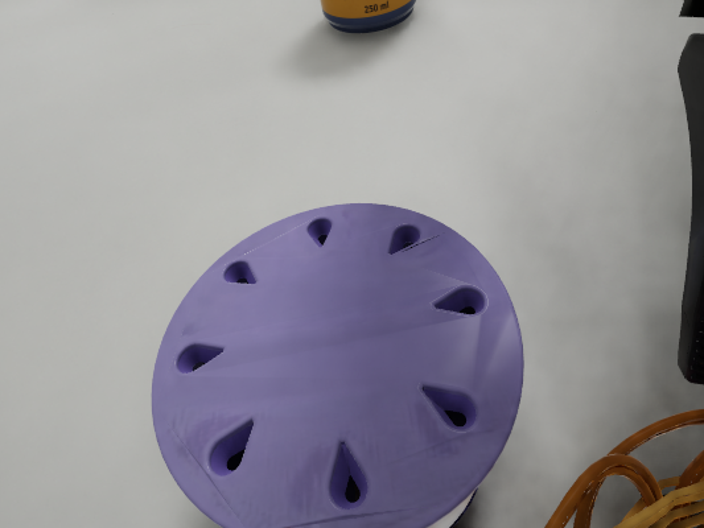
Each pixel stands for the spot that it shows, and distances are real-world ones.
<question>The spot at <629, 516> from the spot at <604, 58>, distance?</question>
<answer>~23.1 centimeters</answer>
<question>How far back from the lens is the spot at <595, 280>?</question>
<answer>~15.6 centimeters</answer>
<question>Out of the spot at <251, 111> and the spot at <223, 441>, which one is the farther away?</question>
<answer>the spot at <251, 111></answer>
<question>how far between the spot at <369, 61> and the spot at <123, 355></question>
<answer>~20.8 centimeters</answer>
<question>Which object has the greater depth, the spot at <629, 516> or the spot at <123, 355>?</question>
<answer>the spot at <123, 355></answer>
